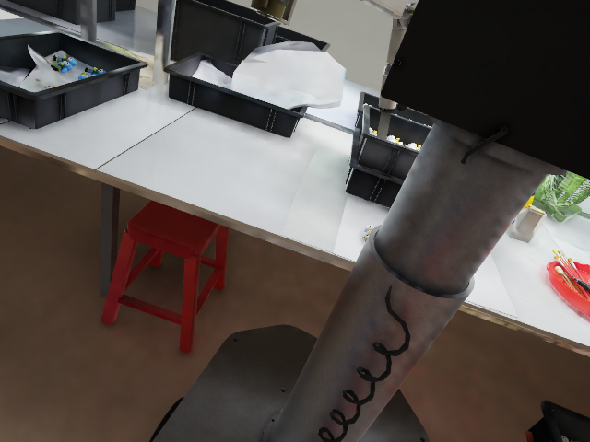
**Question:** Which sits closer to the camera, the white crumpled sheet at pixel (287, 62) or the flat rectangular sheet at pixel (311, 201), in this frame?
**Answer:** flat rectangular sheet

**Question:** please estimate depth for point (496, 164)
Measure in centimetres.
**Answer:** 39.7

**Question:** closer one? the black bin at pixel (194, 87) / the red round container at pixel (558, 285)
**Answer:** red round container

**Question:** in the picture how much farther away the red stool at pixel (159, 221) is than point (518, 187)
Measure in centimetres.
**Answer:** 81.3

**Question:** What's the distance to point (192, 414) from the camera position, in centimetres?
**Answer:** 85.0

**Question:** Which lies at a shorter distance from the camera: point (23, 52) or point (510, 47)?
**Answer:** point (510, 47)

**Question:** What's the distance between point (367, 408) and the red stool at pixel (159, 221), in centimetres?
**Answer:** 86.3

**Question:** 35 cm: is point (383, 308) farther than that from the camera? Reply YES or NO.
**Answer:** YES

